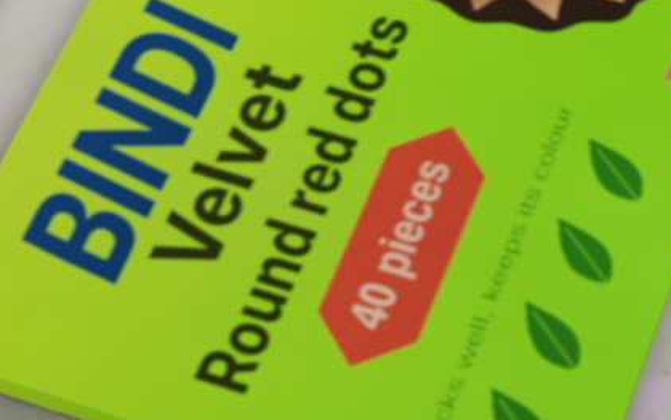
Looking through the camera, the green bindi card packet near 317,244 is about three hundred seventy-six millimetres away.
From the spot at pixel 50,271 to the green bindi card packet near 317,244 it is thirty-one millimetres.
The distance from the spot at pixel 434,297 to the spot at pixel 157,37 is fifty-one millimetres.
